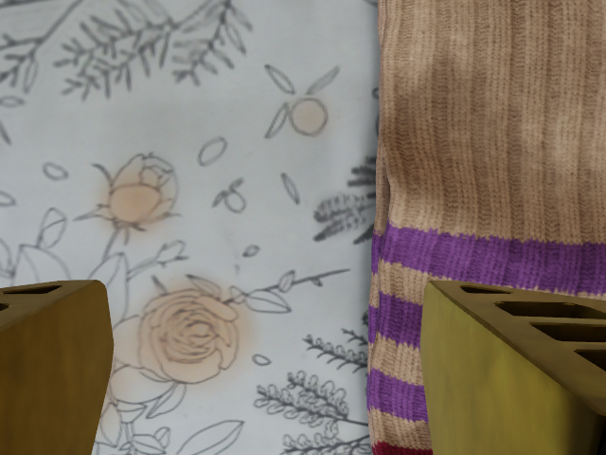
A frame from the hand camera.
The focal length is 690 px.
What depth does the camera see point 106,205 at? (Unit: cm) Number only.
17.5
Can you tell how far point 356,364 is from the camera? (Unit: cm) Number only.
18.5
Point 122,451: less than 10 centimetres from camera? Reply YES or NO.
NO.
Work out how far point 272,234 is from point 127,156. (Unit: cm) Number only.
4.1
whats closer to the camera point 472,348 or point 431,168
point 472,348
